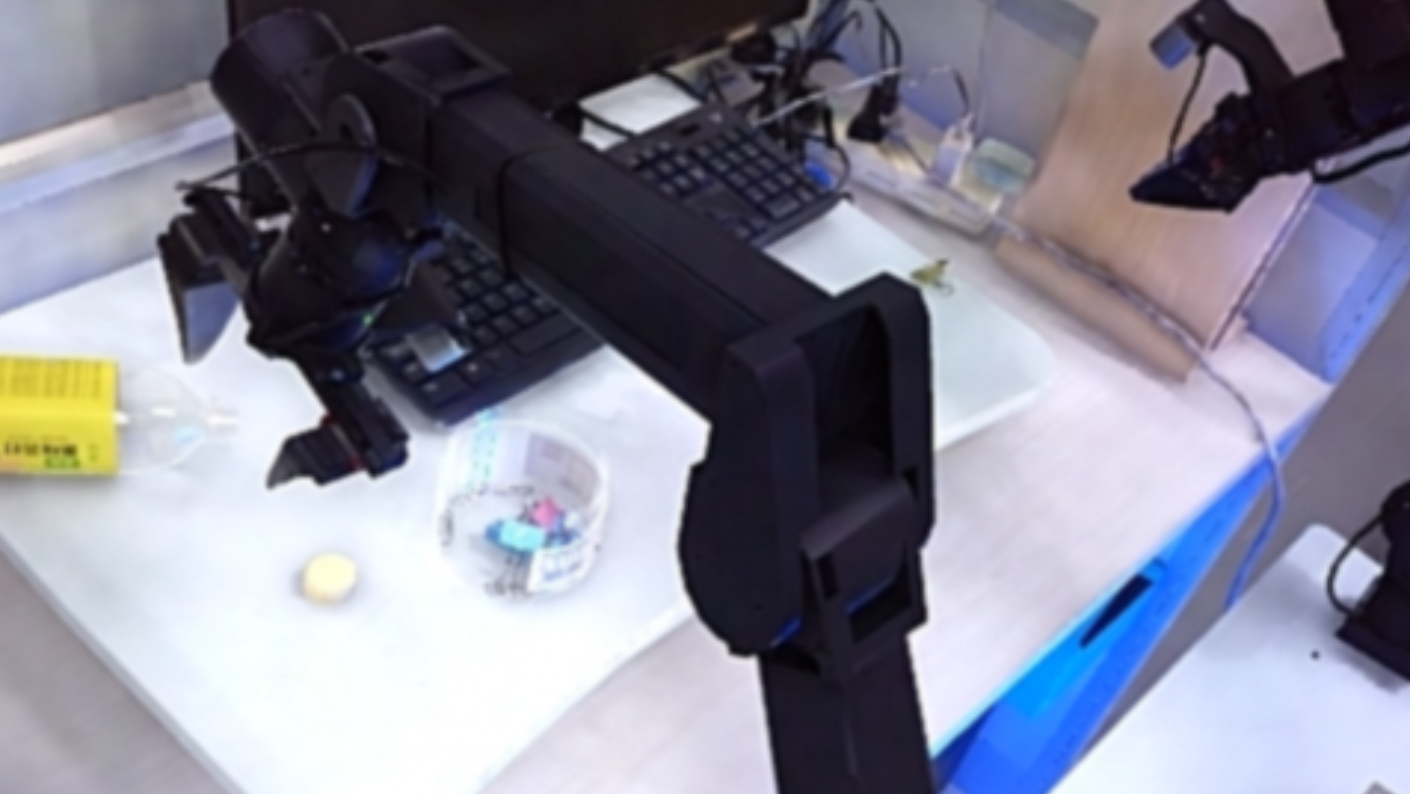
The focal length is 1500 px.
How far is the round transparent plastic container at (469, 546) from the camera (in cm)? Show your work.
Actual size ~ 11.9 cm
Edges: (509, 597), (533, 406)
Size in the image = sqrt((533 - 509)**2 + (597 - 406)**2) = 193 px
Depth = focal length * actual size / size in the image = 1500 * 11.9 / 193 = 92.5 cm
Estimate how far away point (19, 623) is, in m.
0.883
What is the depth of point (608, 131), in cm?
124.6
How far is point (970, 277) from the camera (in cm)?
131.9
